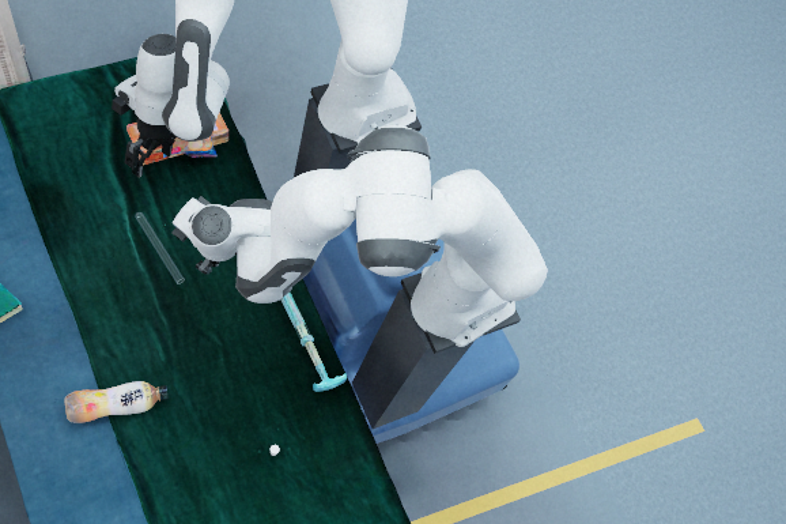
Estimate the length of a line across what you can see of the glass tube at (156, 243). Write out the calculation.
Actual size ~ 19.4 cm
Opposite edges: (137, 212), (181, 282)
Apparent size = sqrt((181 - 137)**2 + (282 - 212)**2) = 83 px
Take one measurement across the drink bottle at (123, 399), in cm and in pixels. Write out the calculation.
Actual size ~ 18.6 cm
Opposite edges: (65, 409), (158, 394)
Apparent size = sqrt((158 - 65)**2 + (409 - 394)**2) = 94 px
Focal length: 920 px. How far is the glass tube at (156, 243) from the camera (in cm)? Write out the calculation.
Distance from the camera = focal length * actual size / apparent size = 920 * 19.4 / 83 = 215.0 cm
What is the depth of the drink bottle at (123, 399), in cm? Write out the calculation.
Distance from the camera = focal length * actual size / apparent size = 920 * 18.6 / 94 = 182.0 cm
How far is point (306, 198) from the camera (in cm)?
133.7
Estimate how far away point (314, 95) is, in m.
2.08
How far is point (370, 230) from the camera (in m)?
1.31
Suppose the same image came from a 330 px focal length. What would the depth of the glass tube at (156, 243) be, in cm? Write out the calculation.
Distance from the camera = focal length * actual size / apparent size = 330 * 19.4 / 83 = 77.1 cm
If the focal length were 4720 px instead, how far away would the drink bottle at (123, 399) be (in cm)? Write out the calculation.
Distance from the camera = focal length * actual size / apparent size = 4720 * 18.6 / 94 = 934.0 cm
